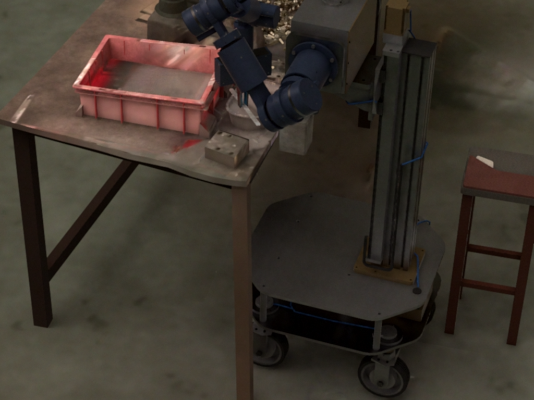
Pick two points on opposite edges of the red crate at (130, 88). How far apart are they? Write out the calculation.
Actual size ≈ 44.7 cm
Edges: (81, 72), (228, 94)
Size in the image = sqrt((228 - 81)^2 + (94 - 72)^2) = 149 px
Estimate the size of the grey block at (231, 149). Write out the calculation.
Actual size ≈ 11.3 cm
Edges: (208, 141), (245, 155)
Size in the image = sqrt((245 - 208)^2 + (155 - 141)^2) = 40 px
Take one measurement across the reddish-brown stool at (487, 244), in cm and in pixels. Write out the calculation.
Actual size ≈ 23.8 cm
Edges: (456, 241), (532, 250)
Size in the image = sqrt((532 - 456)^2 + (250 - 241)^2) = 77 px
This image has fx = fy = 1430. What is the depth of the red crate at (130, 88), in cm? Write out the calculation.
Distance = focal length * actual size / size in the image = 1430 * 44.7 / 149 = 429.0 cm
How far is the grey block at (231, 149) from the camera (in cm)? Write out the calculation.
Distance = focal length * actual size / size in the image = 1430 * 11.3 / 40 = 404.0 cm
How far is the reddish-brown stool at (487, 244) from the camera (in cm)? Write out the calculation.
Distance = focal length * actual size / size in the image = 1430 * 23.8 / 77 = 442.0 cm
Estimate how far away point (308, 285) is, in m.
4.359
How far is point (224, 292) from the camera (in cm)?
492.2
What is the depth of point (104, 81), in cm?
432.1
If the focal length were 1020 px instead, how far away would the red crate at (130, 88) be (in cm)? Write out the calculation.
Distance = focal length * actual size / size in the image = 1020 * 44.7 / 149 = 306.0 cm
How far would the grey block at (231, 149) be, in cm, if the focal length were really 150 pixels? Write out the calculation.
Distance = focal length * actual size / size in the image = 150 * 11.3 / 40 = 42.4 cm
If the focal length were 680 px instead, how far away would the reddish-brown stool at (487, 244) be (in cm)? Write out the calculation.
Distance = focal length * actual size / size in the image = 680 * 23.8 / 77 = 210.2 cm
